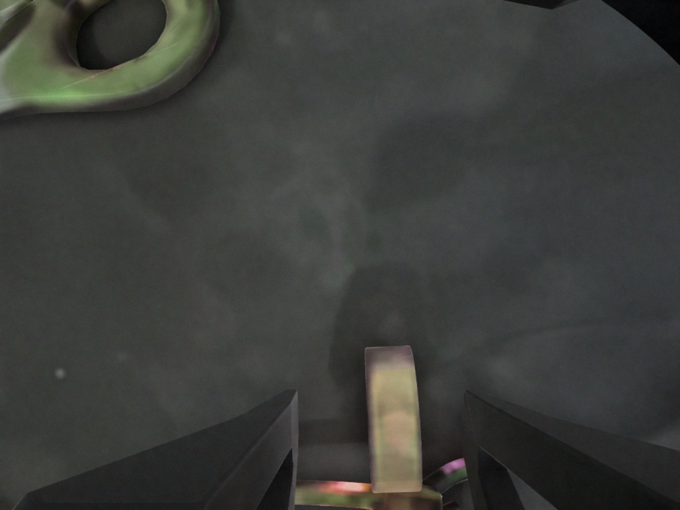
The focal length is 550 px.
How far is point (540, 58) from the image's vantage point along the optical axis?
166mm

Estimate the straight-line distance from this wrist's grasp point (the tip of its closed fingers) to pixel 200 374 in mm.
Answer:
54

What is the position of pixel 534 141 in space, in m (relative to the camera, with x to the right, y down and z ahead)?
(0.057, -0.033, 0.162)

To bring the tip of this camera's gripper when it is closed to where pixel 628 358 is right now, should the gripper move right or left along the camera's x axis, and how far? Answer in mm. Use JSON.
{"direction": "right", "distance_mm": 70}

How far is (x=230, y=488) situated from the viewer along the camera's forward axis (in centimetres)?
6.2

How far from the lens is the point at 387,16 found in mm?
168

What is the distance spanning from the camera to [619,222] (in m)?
0.159

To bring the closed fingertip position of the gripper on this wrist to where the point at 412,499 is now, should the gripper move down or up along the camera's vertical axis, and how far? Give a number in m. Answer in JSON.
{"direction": "down", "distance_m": 0.020}

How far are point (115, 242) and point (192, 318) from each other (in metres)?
0.031

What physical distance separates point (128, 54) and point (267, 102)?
0.044 m

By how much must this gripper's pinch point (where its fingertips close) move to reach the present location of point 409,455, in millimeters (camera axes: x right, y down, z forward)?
(5, 5, -10)

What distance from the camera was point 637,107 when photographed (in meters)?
0.164

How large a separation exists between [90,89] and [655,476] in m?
0.155

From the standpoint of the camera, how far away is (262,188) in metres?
0.160

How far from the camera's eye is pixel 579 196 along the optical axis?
0.160 meters

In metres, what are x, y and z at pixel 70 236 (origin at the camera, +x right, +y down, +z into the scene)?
(-0.077, -0.005, 0.158)

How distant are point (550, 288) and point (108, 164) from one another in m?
0.132

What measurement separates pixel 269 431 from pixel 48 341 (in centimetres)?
9.8

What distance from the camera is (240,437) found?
78 millimetres

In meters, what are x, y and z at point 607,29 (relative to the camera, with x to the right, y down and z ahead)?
(0.081, -0.068, 0.167)

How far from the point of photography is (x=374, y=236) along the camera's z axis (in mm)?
158

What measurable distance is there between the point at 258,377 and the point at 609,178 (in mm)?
115
